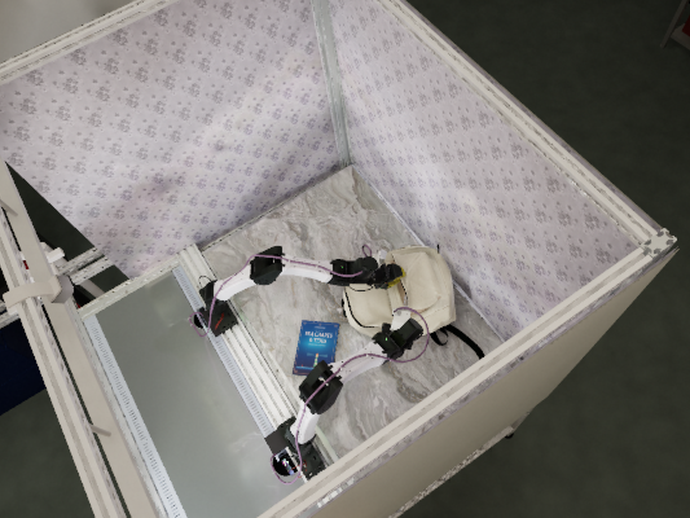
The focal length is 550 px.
What distance separates point (310, 104) from the camera?
roughly 2.02 m
What distance separates point (378, 18) from the camera?
roughly 1.46 m
What distance separates point (572, 311) from the camera?
roughly 0.91 m
What distance separates point (650, 304) from the camera?
roughly 2.71 m
What distance separates point (685, 223) from the camera?
roughly 2.89 m
